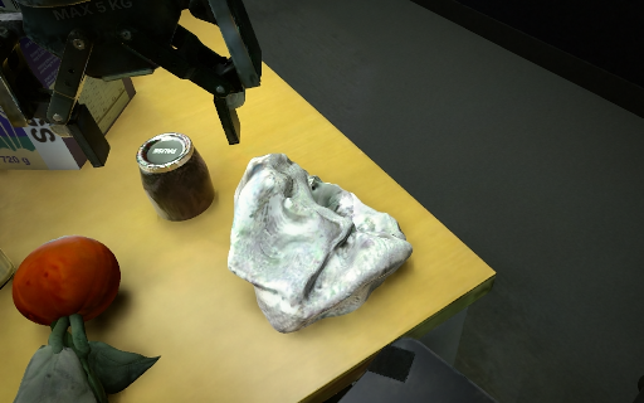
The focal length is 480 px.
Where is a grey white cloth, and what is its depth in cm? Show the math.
Location: (296, 251)
Endpoints: (234, 213), (370, 294)
Apparent size = √((370 − 234)² + (294 − 213)²) = 158 px
Physical size ≈ 13.7 cm
Distance = focal length × physical size / apparent size = 480 × 13.7 / 158 = 41.6 cm
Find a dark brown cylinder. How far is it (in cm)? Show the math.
Location: (170, 173)
Endpoints: (154, 136), (194, 217)
Apparent size = √((194 − 154)² + (217 − 136)²) = 90 px
Physical size ≈ 9.1 cm
Distance = focal length × physical size / apparent size = 480 × 9.1 / 90 = 48.5 cm
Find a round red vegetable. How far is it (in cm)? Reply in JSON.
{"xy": [79, 280], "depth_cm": 38.3}
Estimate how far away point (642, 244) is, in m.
1.32
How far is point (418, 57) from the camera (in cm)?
210.7
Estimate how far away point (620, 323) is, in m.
1.17
